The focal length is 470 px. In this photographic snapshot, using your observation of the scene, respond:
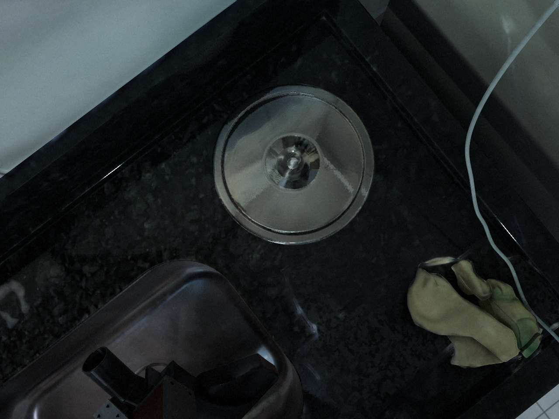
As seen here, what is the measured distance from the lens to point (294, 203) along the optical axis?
2.185 feet

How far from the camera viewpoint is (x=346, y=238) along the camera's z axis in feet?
2.195

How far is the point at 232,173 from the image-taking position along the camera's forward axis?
0.673 m

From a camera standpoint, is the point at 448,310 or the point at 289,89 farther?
the point at 289,89

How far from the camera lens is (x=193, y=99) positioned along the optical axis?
66.6cm

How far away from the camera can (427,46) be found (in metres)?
0.757

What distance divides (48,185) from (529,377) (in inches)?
26.74

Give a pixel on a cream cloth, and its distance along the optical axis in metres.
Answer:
[493, 335], 0.588 metres

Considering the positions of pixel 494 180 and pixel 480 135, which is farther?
pixel 480 135

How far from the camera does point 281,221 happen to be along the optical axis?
667 mm

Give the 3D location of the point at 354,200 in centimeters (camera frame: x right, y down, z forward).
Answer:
(10.7, -1.2, 67.0)

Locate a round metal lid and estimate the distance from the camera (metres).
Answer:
[288, 155], 0.685 metres

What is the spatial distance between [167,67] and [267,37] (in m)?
0.168

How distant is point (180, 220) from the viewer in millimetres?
676

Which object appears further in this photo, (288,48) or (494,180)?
(288,48)

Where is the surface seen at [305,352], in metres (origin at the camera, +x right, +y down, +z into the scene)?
(0.037, 0.200, 0.659)

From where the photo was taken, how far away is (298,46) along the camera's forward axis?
2.266 ft

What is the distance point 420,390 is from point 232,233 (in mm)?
343

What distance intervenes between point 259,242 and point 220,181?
4.09 inches
